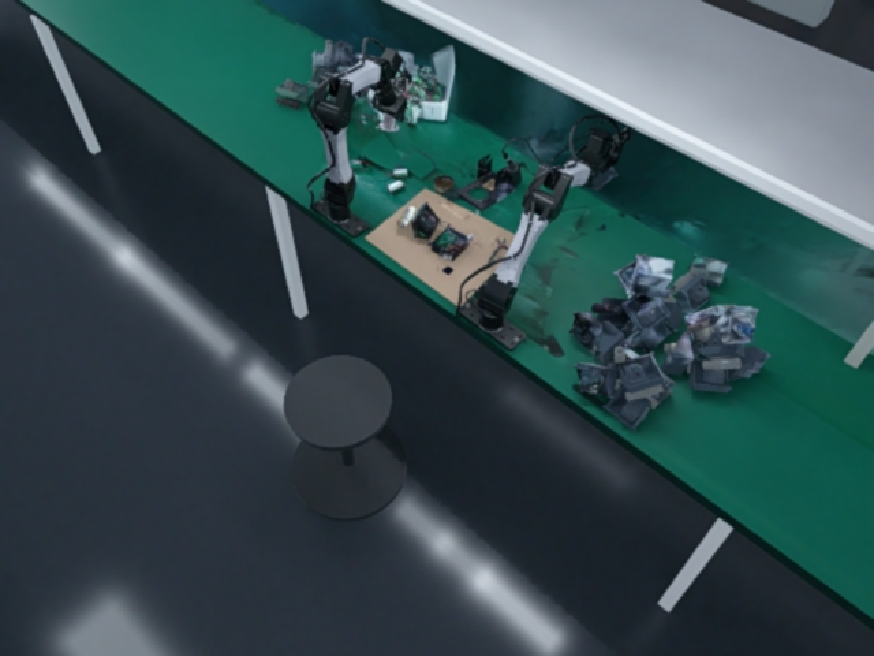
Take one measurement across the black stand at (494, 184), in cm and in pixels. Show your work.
True size ~ 13.3 cm
Opposite edges: (477, 172), (509, 194)
Size in the image = sqrt((509 - 477)**2 + (194 - 172)**2) = 39 px
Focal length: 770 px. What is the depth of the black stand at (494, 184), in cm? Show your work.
Distance = focal length * true size / size in the image = 770 * 13.3 / 39 = 262.6 cm
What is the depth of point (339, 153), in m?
2.18
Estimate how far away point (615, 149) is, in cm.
225.8
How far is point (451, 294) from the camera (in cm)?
219.8
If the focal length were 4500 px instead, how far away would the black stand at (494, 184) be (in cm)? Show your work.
Distance = focal length * true size / size in the image = 4500 * 13.3 / 39 = 1534.6 cm
